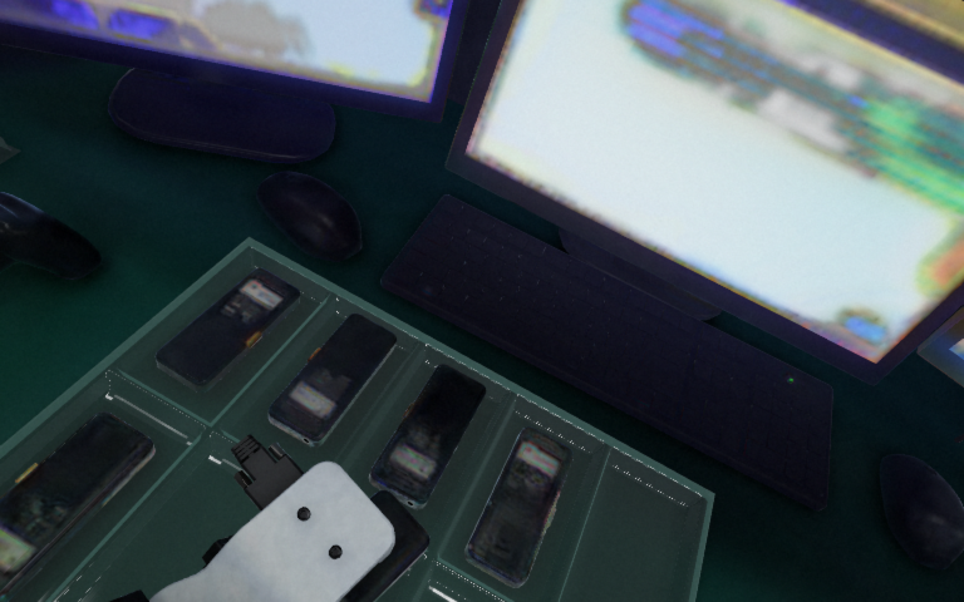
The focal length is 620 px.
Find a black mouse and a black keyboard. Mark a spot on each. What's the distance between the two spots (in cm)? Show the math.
Black mouse: pixel (316, 202), depth ≈ 55.1 cm
Black keyboard: pixel (466, 250), depth ≈ 59.4 cm
Gap in the image plane ≈ 13.8 cm
Depth gap = 59.4 - 55.1 = 4.3 cm
Straight-line distance = sqrt(gap in the image plane^2 + depth gap^2) = sqrt(13.8^2 + 4.3^2) = 14.5 cm
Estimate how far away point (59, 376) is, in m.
0.433
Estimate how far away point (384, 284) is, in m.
0.554
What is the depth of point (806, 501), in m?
0.526
